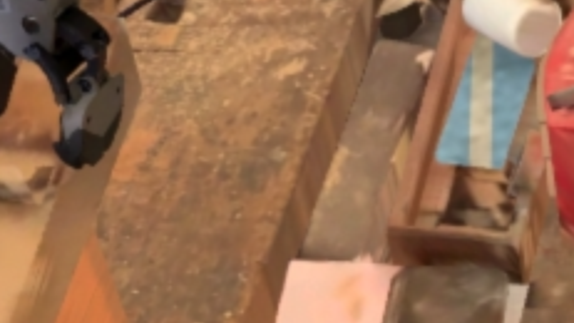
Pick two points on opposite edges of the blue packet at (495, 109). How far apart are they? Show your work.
True span ≈ 5.9 cm
Opposite edges: (454, 96), (519, 117)
Span in pixels = √((519 − 454)² + (117 − 96)²) = 68 px
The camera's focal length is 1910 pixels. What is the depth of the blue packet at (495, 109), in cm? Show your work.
Distance from the camera = focal length × true span ÷ span in pixels = 1910 × 5.9 ÷ 68 = 165.7 cm
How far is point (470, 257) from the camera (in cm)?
146.3
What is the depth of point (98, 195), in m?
1.196
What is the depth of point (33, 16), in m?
1.126
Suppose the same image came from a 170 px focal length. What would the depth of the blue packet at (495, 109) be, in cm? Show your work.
Distance from the camera = focal length × true span ÷ span in pixels = 170 × 5.9 ÷ 68 = 14.8 cm
